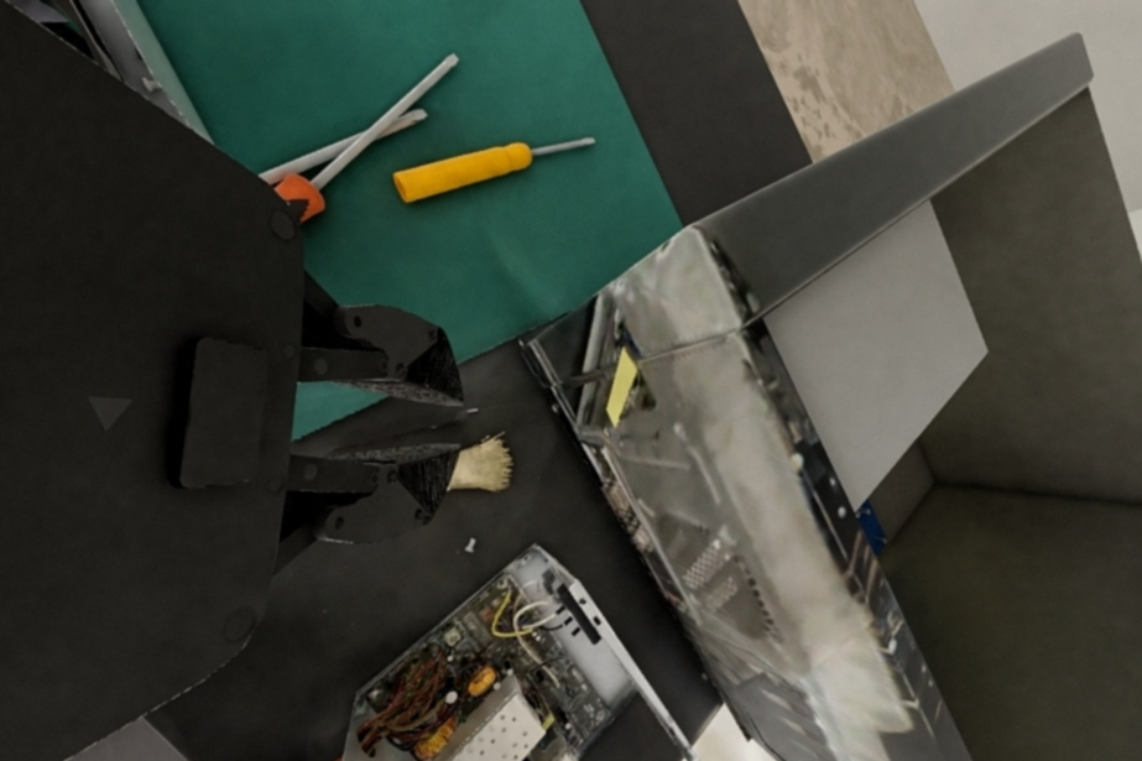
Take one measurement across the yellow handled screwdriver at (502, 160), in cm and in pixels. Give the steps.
Physical size ≈ 16.2 cm
Endpoints: (397, 188), (589, 138)
Size in the image = sqrt((589 - 397)^2 + (188 - 138)^2) = 198 px
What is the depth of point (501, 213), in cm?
30.7
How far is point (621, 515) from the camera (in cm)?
32.7
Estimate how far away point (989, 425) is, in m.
0.44
